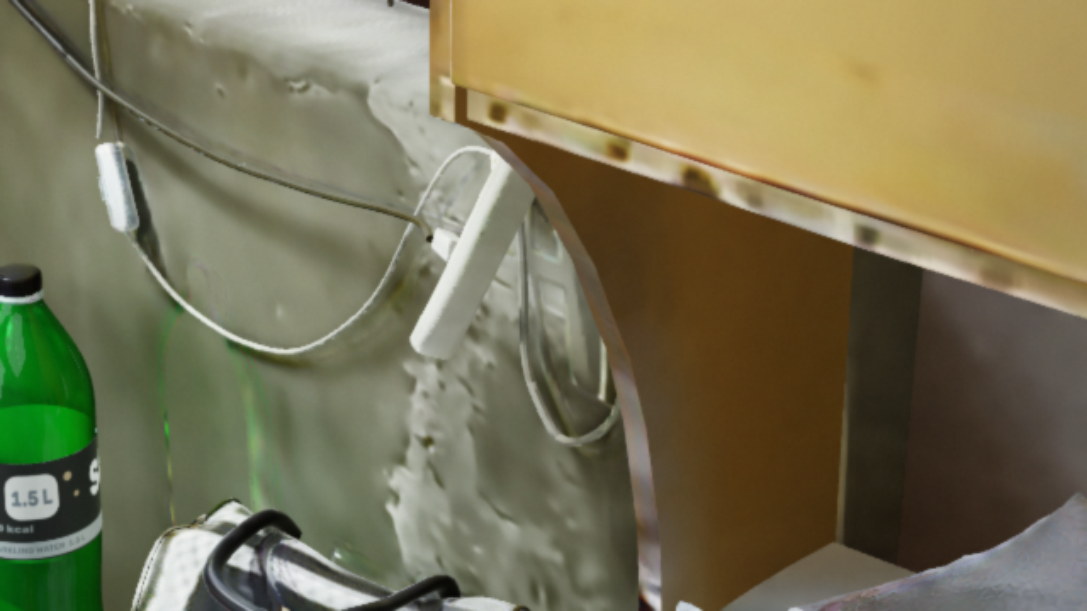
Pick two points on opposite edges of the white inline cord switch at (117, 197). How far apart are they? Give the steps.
Actual size: about 5.8 cm
Endpoints: (105, 144), (125, 230)
Apparent size = sqrt((125 - 105)^2 + (230 - 144)^2) = 88 px
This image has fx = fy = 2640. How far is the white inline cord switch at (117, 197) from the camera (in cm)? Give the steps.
Depth = focal length * actual size / apparent size = 2640 * 5.8 / 88 = 174.0 cm
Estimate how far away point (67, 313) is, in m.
1.836
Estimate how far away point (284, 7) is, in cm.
169.2
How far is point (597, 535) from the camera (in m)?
1.559
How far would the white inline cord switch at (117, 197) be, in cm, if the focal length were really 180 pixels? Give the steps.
Depth = focal length * actual size / apparent size = 180 * 5.8 / 88 = 11.9 cm
